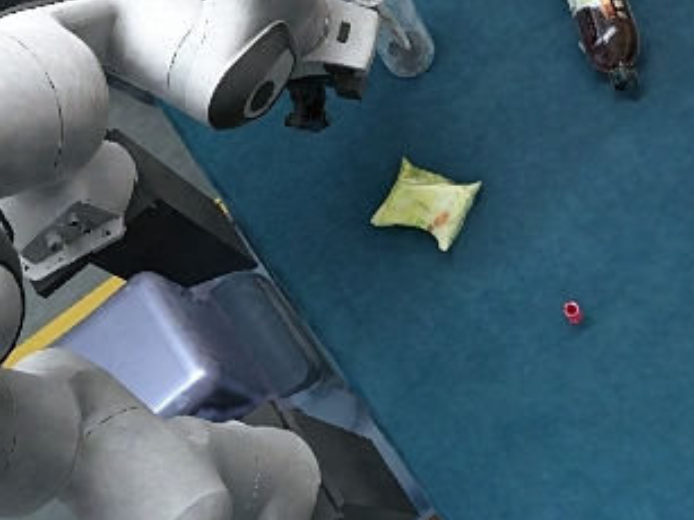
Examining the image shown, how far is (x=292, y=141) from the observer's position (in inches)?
51.13

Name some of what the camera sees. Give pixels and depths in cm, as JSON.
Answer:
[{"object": "yellow green snack bag", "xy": [426, 204], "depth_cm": 117.0}, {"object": "clear bottle", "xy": [414, 55], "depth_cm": 121.9}, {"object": "dark brown drink bottle", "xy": [602, 1], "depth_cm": 113.5}]

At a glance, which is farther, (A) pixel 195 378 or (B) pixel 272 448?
(A) pixel 195 378

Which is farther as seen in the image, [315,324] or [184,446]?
[315,324]

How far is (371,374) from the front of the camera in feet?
3.825

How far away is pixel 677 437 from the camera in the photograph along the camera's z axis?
102.8 cm

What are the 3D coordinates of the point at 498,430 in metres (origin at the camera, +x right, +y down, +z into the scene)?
(0.172, 0.193, 1.095)

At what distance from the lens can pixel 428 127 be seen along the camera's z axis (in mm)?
1236

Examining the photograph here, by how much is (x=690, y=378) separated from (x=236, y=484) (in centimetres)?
49.6

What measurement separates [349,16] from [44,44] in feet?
1.217

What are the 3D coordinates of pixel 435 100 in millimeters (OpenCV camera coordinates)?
(112, -202, 1244)

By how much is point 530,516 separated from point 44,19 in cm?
70.5

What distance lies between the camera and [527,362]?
43.54 inches

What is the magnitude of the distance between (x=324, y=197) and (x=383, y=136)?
0.109m

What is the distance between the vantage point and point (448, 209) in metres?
1.157

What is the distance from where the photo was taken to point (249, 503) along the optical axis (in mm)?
1007

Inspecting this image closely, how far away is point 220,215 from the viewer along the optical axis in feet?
5.395

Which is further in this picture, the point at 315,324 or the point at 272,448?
the point at 315,324
